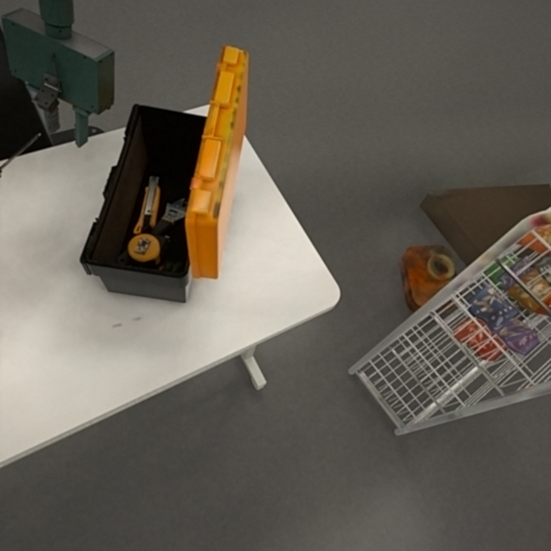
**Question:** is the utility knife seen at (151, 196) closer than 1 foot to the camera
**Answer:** no

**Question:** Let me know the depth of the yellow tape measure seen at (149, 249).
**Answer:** The camera is 2.8 feet from the yellow tape measure seen at (149, 249).

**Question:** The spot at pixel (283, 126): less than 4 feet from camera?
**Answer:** no

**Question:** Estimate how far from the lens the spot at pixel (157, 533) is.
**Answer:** 4.4 feet from the camera.

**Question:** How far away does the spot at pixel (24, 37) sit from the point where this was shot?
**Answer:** Somewhere near 2.1 feet.

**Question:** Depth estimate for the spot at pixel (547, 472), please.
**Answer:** 5.2 feet.

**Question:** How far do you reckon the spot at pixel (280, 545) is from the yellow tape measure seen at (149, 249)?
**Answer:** Roughly 3.4 feet in a straight line.

